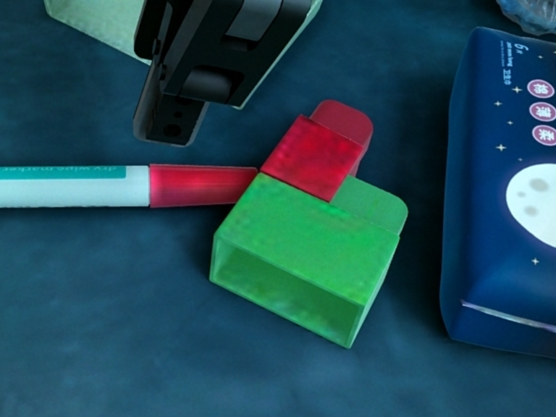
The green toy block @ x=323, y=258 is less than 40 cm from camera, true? Yes
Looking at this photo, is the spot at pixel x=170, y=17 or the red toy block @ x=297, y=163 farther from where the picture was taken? The red toy block @ x=297, y=163
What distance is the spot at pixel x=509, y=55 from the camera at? Roughly 37.2 cm
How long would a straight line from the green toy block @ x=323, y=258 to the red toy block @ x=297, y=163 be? Roughly 4.8 cm
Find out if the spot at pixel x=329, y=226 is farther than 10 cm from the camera Yes
